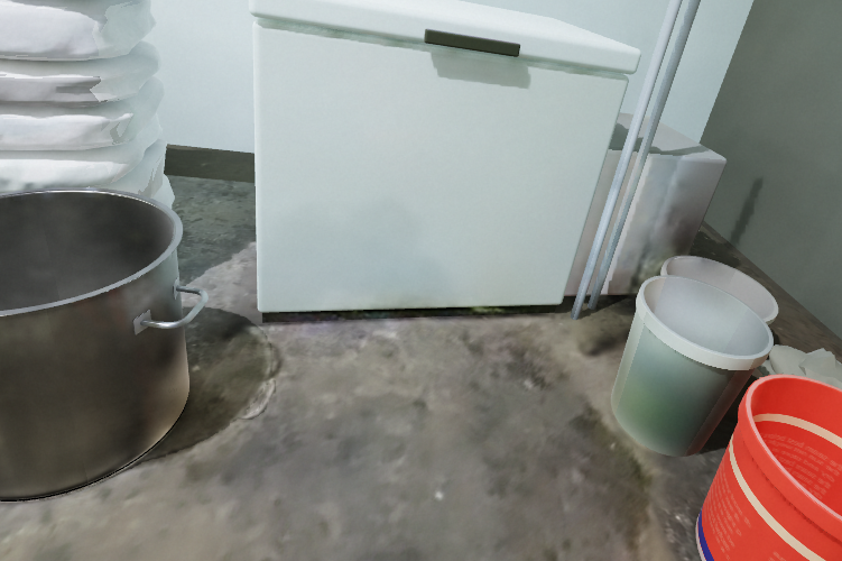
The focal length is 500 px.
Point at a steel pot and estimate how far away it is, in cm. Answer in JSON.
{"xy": [88, 380], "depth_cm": 80.3}
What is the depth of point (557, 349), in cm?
146.0
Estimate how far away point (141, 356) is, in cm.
87.1
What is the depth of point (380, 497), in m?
0.97
